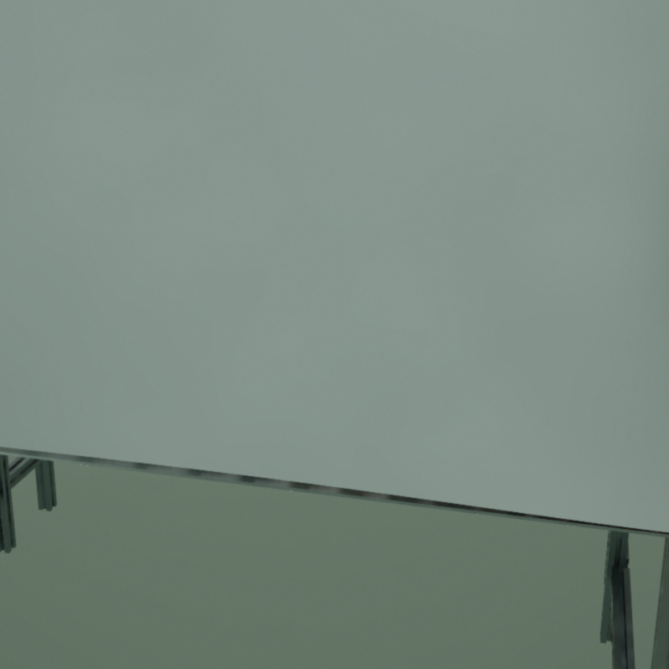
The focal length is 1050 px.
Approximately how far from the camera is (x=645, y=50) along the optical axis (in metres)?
0.767

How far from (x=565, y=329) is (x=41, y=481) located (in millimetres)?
1696

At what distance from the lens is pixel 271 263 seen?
882mm

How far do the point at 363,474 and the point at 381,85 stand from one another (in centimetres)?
34.1

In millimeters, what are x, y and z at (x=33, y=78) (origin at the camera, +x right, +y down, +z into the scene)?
(-252, -215, 870)

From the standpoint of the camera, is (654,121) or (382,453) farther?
(382,453)

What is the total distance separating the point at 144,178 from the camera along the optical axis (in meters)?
0.880

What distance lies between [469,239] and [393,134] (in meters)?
0.102

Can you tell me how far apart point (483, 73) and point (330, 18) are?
0.124 m

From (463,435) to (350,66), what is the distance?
1.050 ft

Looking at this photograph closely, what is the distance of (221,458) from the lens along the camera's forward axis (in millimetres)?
968

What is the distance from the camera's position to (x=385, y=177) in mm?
834

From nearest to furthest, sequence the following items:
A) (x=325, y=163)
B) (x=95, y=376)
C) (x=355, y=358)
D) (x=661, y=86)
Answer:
(x=661, y=86)
(x=325, y=163)
(x=355, y=358)
(x=95, y=376)

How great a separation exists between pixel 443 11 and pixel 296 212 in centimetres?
19.7

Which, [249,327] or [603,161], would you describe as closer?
[603,161]

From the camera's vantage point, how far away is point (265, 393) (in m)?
0.931

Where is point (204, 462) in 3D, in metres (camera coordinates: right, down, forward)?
(-0.121, 0.118, 0.974)

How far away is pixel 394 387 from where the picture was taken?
0.898m

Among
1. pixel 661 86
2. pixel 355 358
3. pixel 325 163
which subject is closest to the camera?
pixel 661 86

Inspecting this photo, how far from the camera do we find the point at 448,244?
0.843 meters

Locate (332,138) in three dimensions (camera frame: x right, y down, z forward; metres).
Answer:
(-0.002, -0.155, 0.833)

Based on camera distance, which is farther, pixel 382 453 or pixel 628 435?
pixel 382 453

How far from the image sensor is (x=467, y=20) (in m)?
0.781
